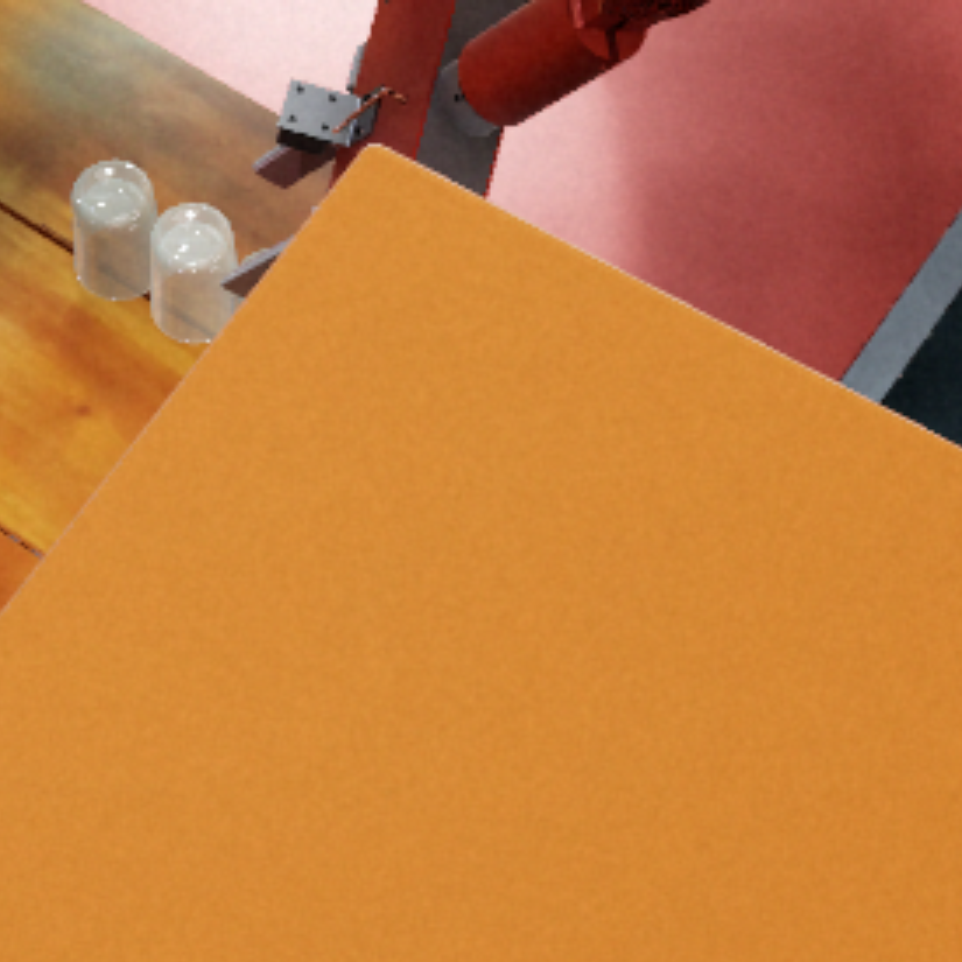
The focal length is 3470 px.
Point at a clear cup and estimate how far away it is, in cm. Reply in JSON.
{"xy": [127, 194], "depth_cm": 179.4}
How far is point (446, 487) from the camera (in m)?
0.992
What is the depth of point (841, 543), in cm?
97.1
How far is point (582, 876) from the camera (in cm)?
94.0
